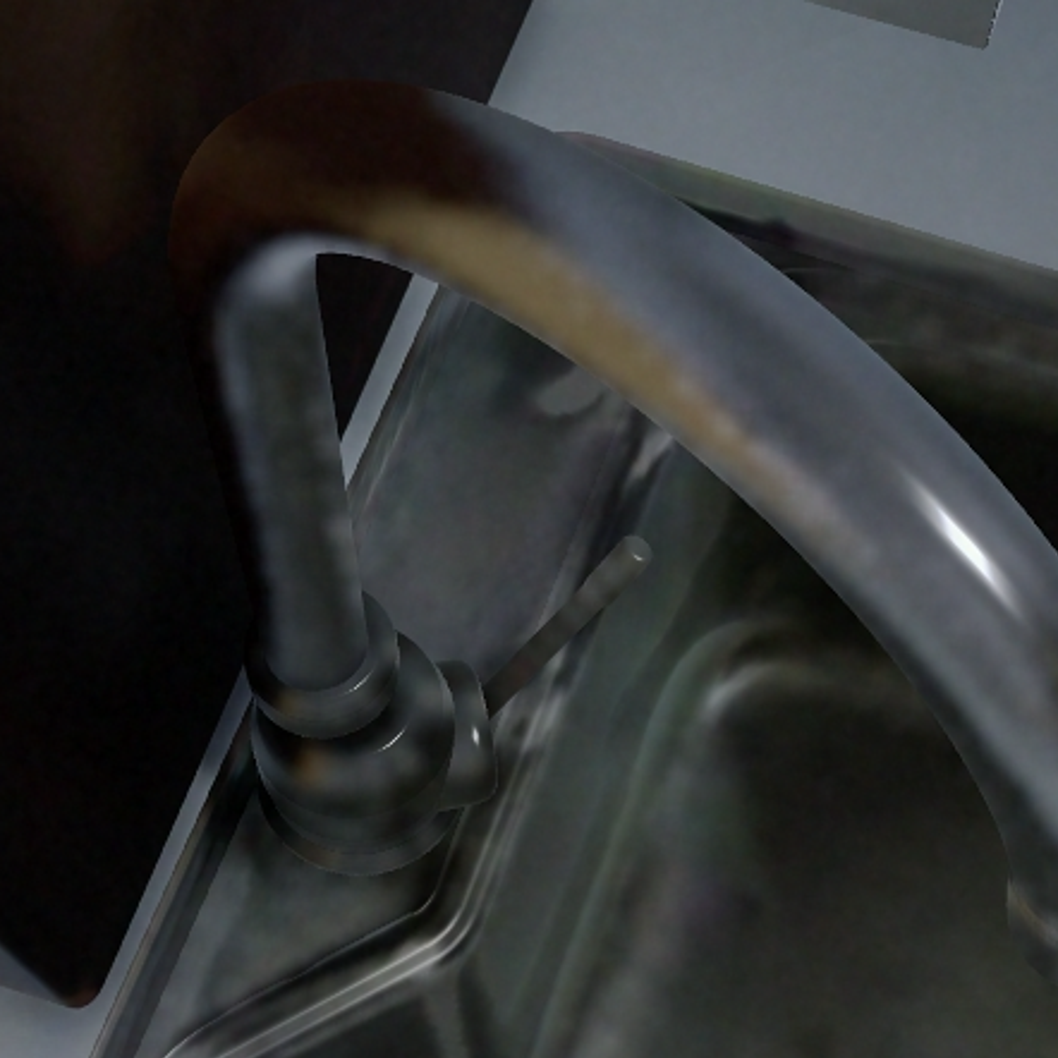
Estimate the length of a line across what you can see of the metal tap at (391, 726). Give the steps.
Actual span ~ 5.4 cm
Opposite edges: (256, 760), (483, 703)
Apparent span = sqrt((483 - 256)**2 + (760 - 703)**2) = 234 px
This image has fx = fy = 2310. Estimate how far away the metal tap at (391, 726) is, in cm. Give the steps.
Depth = focal length * actual span / apparent span = 2310 * 5.4 / 234 = 53.3 cm
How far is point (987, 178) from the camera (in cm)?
61.1
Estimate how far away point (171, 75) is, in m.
0.46
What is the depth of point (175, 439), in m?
0.49
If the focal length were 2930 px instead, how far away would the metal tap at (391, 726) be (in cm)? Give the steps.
Depth = focal length * actual span / apparent span = 2930 * 5.4 / 234 = 67.6 cm
